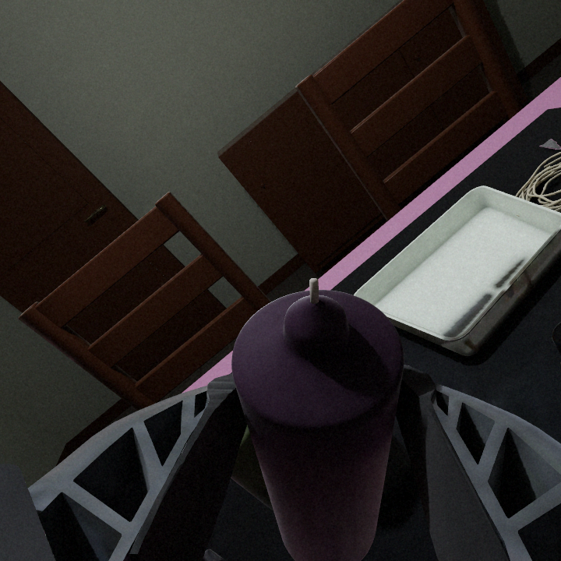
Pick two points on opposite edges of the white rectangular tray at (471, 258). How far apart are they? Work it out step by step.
Real size ≈ 16.1 cm
Edges: (408, 331), (524, 199)
Size in the image = √((524 − 408)² + (331 − 199)²) = 176 px
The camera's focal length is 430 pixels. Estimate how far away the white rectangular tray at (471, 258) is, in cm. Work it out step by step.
Depth = focal length × real size / size in the image = 430 × 16.1 / 176 = 39.3 cm
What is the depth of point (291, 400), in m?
0.085
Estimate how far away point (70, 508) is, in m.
0.064
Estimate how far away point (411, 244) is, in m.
0.445
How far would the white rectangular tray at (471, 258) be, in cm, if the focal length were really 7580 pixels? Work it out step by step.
Depth = focal length × real size / size in the image = 7580 × 16.1 / 176 = 693.4 cm
